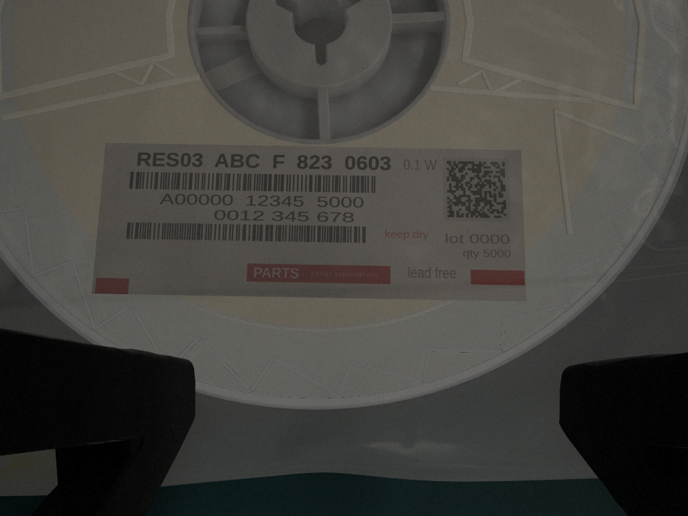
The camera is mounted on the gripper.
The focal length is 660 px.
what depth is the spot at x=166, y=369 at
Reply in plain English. Around 99mm.
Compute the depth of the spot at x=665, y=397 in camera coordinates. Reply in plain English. Somewhere near 83mm.
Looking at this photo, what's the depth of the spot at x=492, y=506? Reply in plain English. Estimated at 145mm.
